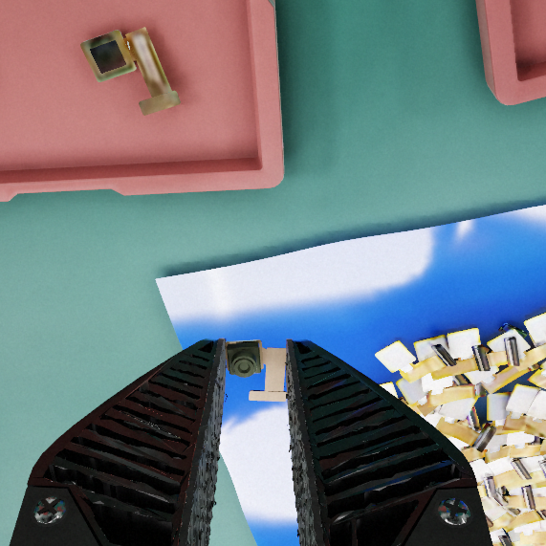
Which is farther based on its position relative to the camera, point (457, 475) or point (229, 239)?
point (229, 239)

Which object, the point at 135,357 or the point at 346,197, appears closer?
the point at 346,197

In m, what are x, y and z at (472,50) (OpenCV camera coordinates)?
(0.042, -0.046, 0.148)

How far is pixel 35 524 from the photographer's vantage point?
102mm

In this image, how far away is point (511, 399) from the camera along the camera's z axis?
0.20 meters

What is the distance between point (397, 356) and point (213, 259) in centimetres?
5.6

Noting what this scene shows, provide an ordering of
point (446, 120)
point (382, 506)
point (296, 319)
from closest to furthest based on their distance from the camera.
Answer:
point (382, 506) < point (446, 120) < point (296, 319)

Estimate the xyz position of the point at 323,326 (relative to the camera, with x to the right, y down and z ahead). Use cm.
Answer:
(1.3, 1.4, 18.5)

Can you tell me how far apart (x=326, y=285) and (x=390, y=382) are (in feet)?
0.12

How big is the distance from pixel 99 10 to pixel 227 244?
6.1cm

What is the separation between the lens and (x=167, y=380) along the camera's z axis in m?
0.13

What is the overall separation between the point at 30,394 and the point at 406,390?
0.11 metres

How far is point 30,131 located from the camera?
0.15 metres

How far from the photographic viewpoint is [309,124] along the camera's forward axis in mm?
157

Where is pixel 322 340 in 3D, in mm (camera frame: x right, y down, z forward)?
(13, 18, 188)

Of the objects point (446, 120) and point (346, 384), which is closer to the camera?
point (346, 384)

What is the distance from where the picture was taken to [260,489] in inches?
8.75

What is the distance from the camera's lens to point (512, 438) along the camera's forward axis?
20.4 centimetres

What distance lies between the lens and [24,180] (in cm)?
15.6

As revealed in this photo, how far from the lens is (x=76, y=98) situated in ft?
0.49

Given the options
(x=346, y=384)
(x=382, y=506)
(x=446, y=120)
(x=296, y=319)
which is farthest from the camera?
(x=296, y=319)

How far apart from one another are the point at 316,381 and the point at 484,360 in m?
0.07
